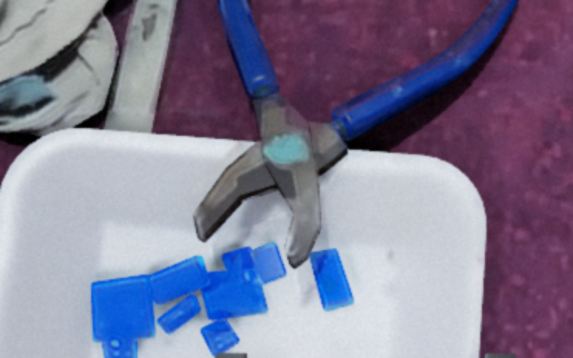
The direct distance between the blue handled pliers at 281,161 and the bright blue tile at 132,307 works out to 7.3 centimetres.
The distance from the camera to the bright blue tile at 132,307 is 23.6 centimetres.
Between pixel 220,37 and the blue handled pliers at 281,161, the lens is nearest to the blue handled pliers at 281,161.
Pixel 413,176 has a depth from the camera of 22.3 centimetres.
